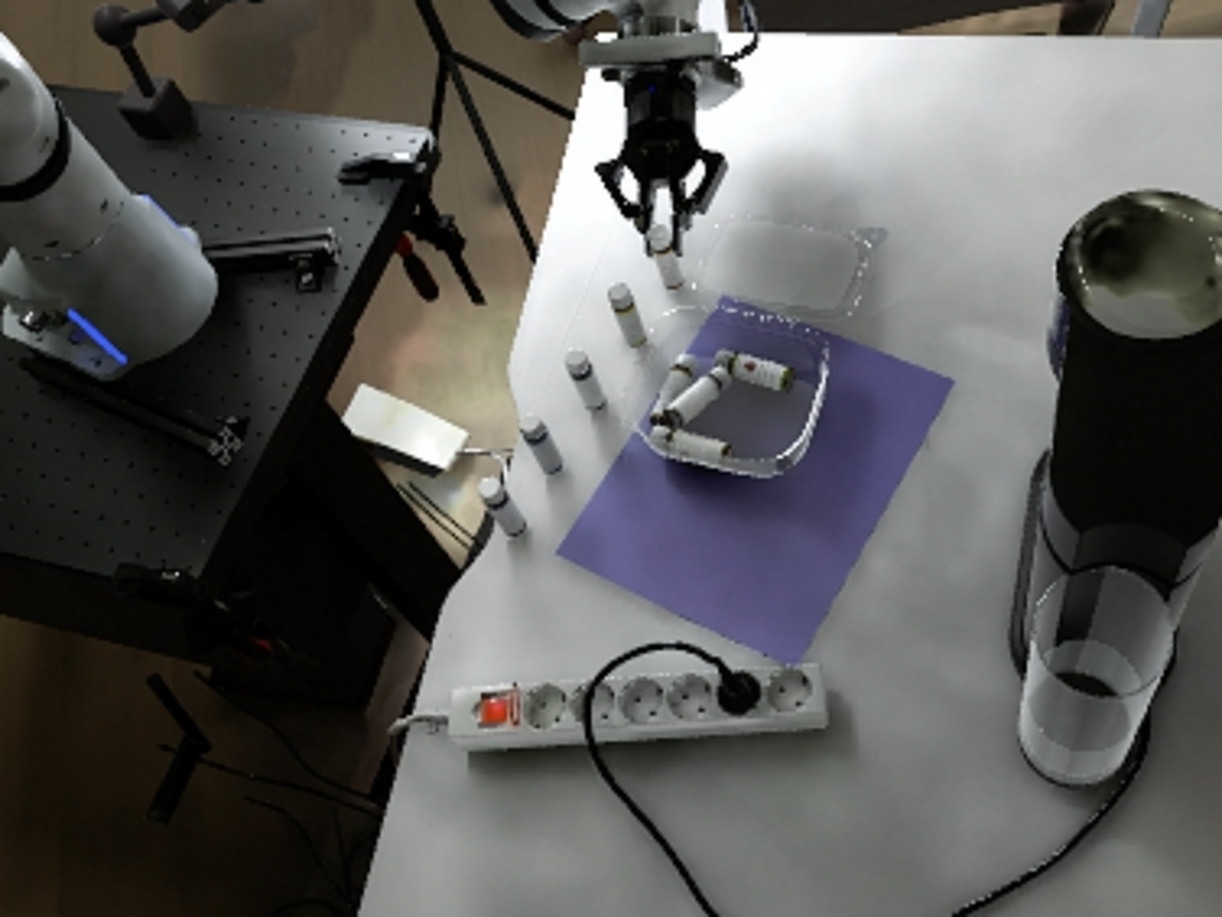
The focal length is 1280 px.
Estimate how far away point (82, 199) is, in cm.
111.8
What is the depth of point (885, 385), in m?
1.23
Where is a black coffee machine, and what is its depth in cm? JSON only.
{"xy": [1145, 447], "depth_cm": 84.5}
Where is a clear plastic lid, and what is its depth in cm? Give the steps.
Location: (817, 271)
Opposite edges: (681, 309), (837, 365)
Size in the image = sqrt((837 - 681)^2 + (365 - 309)^2) = 166 px
Physical size ≈ 16.6 cm
Depth = focal length * physical size / size in the image = 1280 * 16.6 / 166 = 128.0 cm
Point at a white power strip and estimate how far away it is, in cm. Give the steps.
Location: (615, 720)
Opposite edges: (706, 669), (710, 734)
Size in the image = sqrt((710 - 706)^2 + (734 - 669)^2) = 65 px
Physical size ≈ 5.5 cm
Depth = focal length * physical size / size in the image = 1280 * 5.5 / 65 = 108.3 cm
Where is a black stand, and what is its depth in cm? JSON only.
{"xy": [450, 63], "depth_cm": 187.1}
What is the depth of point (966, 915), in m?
1.00
